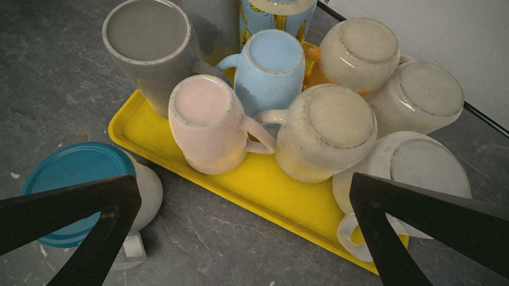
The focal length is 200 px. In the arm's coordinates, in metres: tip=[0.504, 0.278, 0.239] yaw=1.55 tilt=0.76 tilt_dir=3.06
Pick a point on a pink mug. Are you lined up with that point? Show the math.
Pink mug: pixel (196, 104)
Going straight down, the gripper lands at: (240, 205)
Error right in the picture ≈ -0.039 m
Error up in the picture ≈ 0.077 m
Picture right, in the arm's axes = (cos(yaw), sin(yaw)) = (cos(1.55), sin(1.55)) = (0.021, 1.000)
Picture up, in the arm's axes = (-sin(yaw), cos(yaw)) = (-1.000, 0.021)
Move = error right × picture right + error up × picture up = -0.039 × (0.021, 1.000) + 0.077 × (-1.000, 0.021) = (-0.078, -0.037) m
Target = tip + move = (0.504, 0.278) + (-0.078, -0.037) = (0.426, 0.241) m
Length of the move = √((-0.078)² + (-0.037)²) = 0.086 m
Lined up (within 0.02 m)? 0.086 ≥ 0.02, so no
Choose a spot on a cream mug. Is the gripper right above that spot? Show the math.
Cream mug: pixel (312, 125)
Going straight down, the gripper lands at: (240, 205)
Error right in the picture ≈ 0.061 m
Error up in the picture ≈ 0.063 m
Picture right, in the arm's axes = (cos(yaw), sin(yaw)) = (cos(1.55), sin(1.55)) = (0.021, 1.000)
Picture up, in the arm's axes = (-sin(yaw), cos(yaw)) = (-1.000, 0.021)
Move = error right × picture right + error up × picture up = 0.061 × (0.021, 1.000) + 0.063 × (-1.000, 0.021) = (-0.062, 0.062) m
Target = tip + move = (0.504, 0.278) + (-0.062, 0.062) = (0.442, 0.340) m
Length of the move = √((-0.062)² + 0.062²) = 0.088 m
Lined up (within 0.02 m)? 0.088 ≥ 0.02, so no
